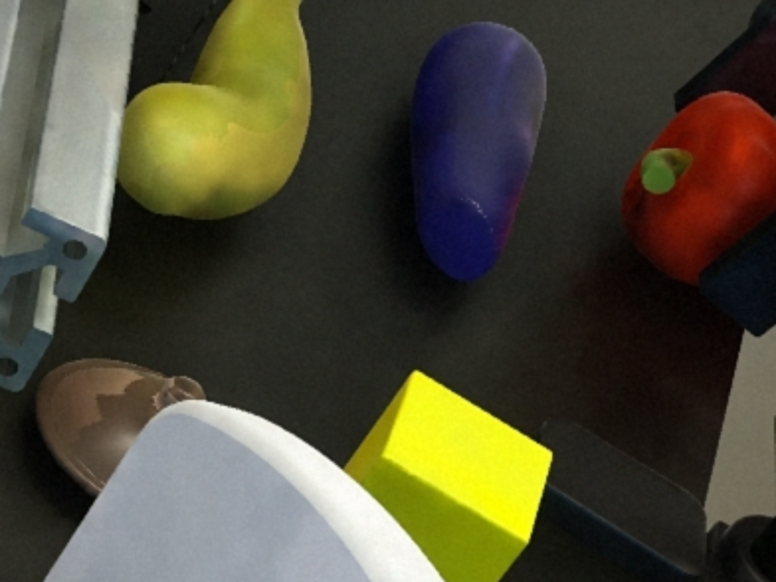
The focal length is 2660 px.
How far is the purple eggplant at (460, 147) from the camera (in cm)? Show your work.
Physical span ≈ 3.0 cm
Opposite edges: (410, 136), (530, 163)
Span in the image = √((530 − 410)² + (163 − 136)²) = 123 px
Distance from the camera = focal length × physical span ÷ span in the image = 2660 × 3.0 ÷ 123 = 64.9 cm
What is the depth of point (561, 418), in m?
0.596
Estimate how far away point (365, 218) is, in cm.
63.1
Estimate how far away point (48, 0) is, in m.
0.548
